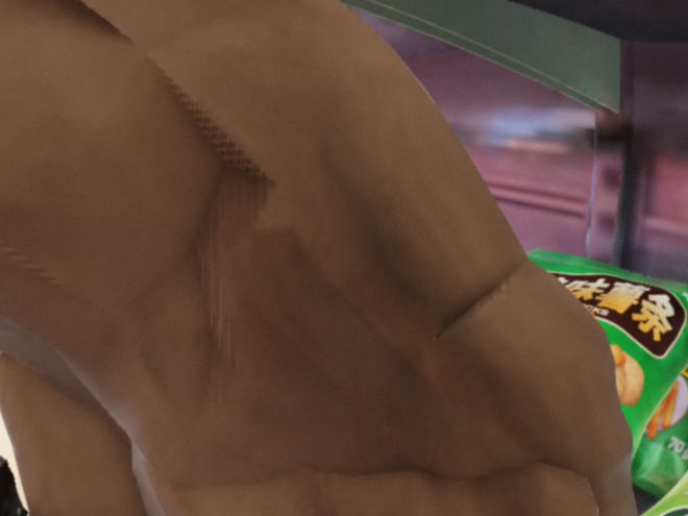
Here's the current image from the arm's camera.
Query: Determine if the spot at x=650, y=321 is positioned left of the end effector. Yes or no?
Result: no
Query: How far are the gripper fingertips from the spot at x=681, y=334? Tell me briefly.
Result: Roughly 27.0 centimetres.
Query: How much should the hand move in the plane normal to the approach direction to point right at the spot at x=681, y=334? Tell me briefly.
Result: Move 23.1 centimetres right and 6.4 centimetres down.
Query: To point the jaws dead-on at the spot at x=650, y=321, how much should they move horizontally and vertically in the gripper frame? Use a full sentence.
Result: It's 20.6 centimetres right and 5.6 centimetres down in the gripper's frame.
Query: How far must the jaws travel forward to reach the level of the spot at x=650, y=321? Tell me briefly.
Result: It's 12.8 centimetres.
